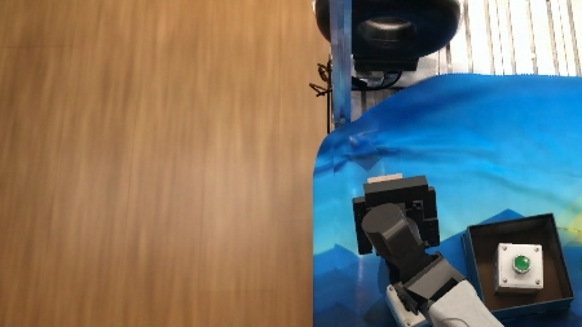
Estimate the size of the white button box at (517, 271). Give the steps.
True span ≈ 9.0 cm
Endpoints: (517, 244), (517, 297)
Span in the image = 297 - 244 = 53 px
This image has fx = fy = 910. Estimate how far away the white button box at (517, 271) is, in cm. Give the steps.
Distance = focal length × true span / span in the image = 910 × 9.0 / 53 = 154.5 cm
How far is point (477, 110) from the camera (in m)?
1.64
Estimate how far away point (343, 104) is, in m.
1.55
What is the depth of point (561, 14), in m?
1.74
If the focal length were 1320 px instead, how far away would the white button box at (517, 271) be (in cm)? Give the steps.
Distance = focal length × true span / span in the image = 1320 × 9.0 / 53 = 224.2 cm
